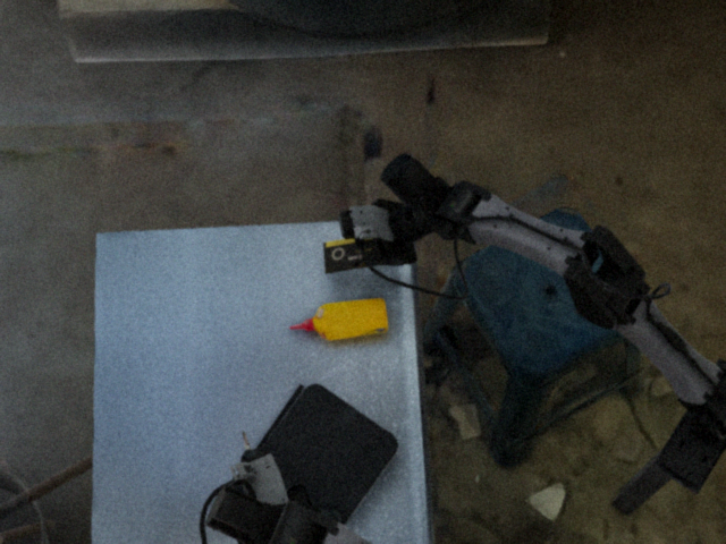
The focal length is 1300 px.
What gripper opening do I need for the yellow bottle at pixel 356,324, in centimeters?
=> 6
Say the depth of the blue plastic stool at pixel 529,326. (in centimeters)
=> 241
camera to the yellow bottle at pixel 356,324 distance pls
(in centimeters)
=> 210
Can u tell how long the yellow bottle at pixel 356,324 is
(in centimeters)
=> 12
